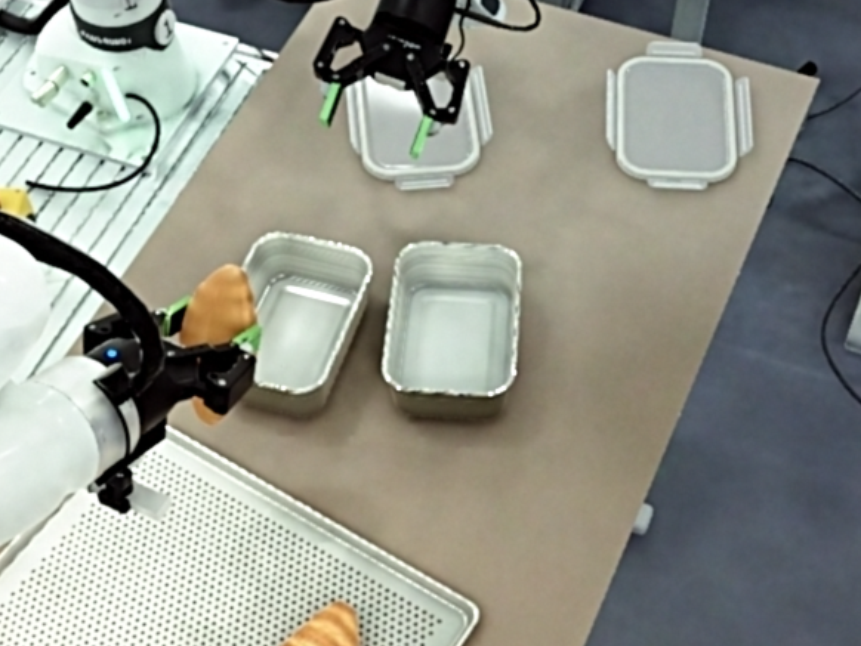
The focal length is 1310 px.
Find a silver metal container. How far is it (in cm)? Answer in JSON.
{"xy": [469, 362], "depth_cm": 133.8}
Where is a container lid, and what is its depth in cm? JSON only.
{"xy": [694, 139], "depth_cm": 148.7}
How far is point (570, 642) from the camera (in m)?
1.177
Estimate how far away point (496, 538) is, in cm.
123.3
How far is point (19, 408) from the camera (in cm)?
90.3
